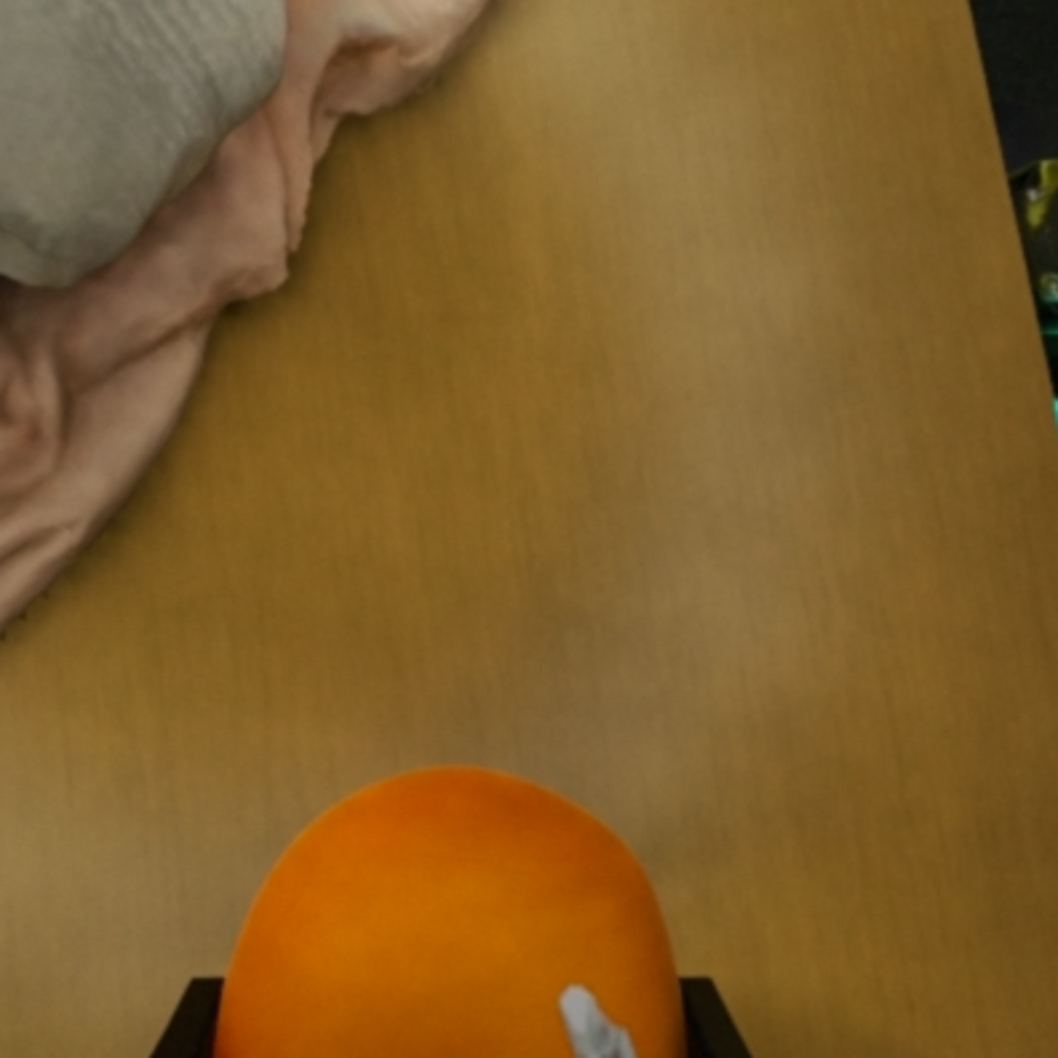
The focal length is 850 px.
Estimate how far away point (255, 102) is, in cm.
19.1
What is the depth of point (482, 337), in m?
0.25
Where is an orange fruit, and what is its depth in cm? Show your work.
Position in the image: (463, 1051)
Endpoints: (214, 1048), (685, 1048)
Span in the image = 685 - 214 = 471 px
Real span ≈ 6.8 cm
Distance from the camera = focal length × real span / span in the image = 850 × 6.8 / 471 = 12.3 cm
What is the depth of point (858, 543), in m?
0.26
